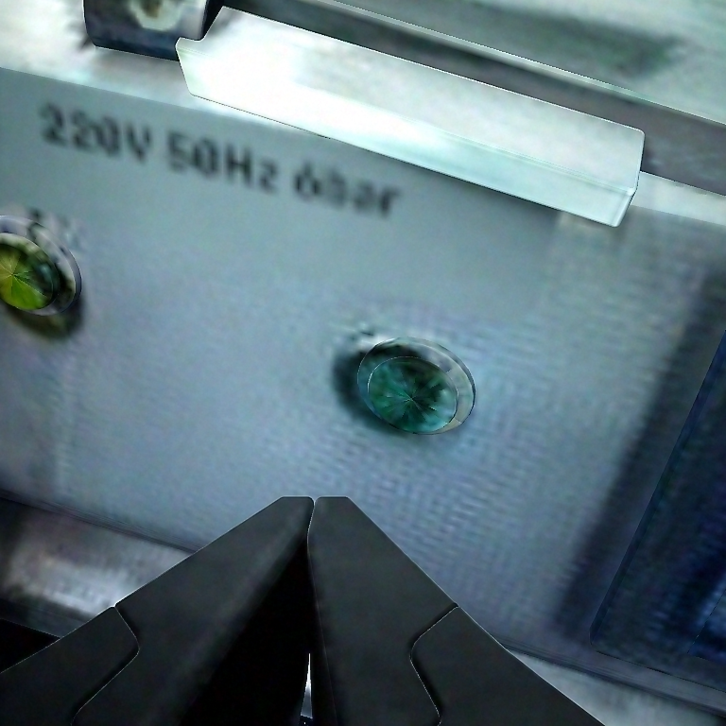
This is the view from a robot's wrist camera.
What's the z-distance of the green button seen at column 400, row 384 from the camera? approx. 14.1 centimetres
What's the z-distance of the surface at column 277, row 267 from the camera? approx. 14.1 centimetres
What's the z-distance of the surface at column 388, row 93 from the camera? approx. 11.6 centimetres
